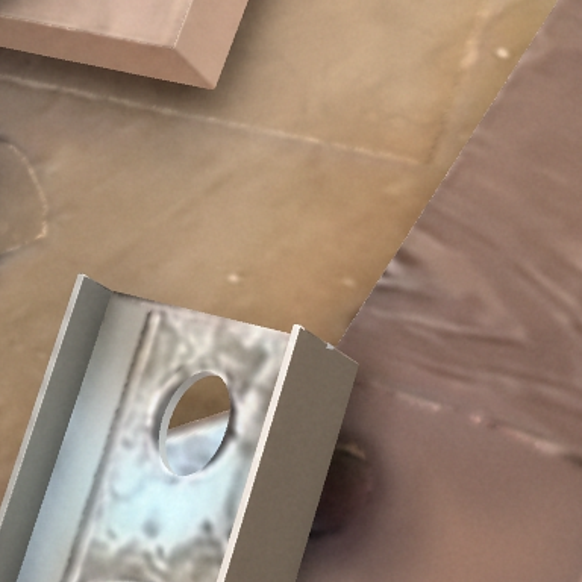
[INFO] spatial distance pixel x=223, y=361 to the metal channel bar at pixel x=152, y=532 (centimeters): 3
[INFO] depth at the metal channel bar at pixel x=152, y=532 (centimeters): 36
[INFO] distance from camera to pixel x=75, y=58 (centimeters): 44
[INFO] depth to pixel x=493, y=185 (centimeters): 37
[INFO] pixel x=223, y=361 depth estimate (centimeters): 36
